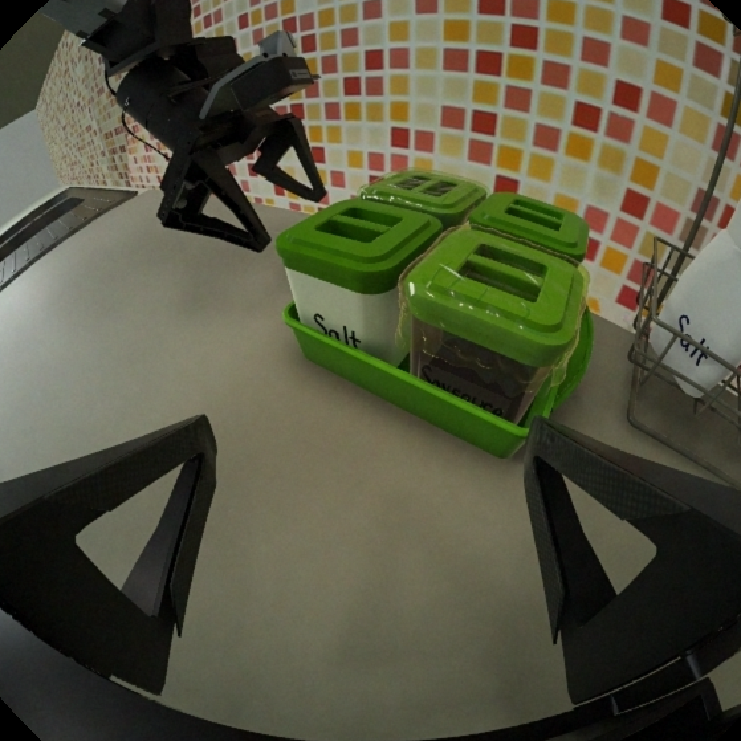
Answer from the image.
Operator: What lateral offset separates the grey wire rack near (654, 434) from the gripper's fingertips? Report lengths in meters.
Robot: The side-to-side move that centers the gripper on the grey wire rack near (654, 434) is 0.181 meters right.
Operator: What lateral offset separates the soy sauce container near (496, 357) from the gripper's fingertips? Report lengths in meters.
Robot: The side-to-side move that centers the gripper on the soy sauce container near (496, 357) is 0.048 meters right.
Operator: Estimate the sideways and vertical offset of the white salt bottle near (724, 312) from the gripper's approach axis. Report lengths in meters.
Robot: The sideways and vertical offset from the gripper's axis to the white salt bottle near (724, 312) is 0.175 meters right and 0.037 meters up.
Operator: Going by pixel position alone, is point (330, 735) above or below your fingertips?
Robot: In the image, point (330, 735) is below the fingertips.
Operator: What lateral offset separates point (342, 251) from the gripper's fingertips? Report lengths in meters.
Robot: The side-to-side move that centers the gripper on point (342, 251) is 0.012 meters left.
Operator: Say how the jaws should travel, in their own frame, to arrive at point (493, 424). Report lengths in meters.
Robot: The fingertips will meet point (493, 424) after a gripper-frame move of 0.056 meters right, 0.030 meters down and 0.045 meters forward.
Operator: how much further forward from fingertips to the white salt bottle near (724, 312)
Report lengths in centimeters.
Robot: Along the tool axis, the white salt bottle near (724, 312) sits beyond the tool tip by 3.4 centimeters.
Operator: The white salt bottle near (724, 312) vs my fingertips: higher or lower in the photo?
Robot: In the photo, the white salt bottle near (724, 312) appears higher than the fingertips.
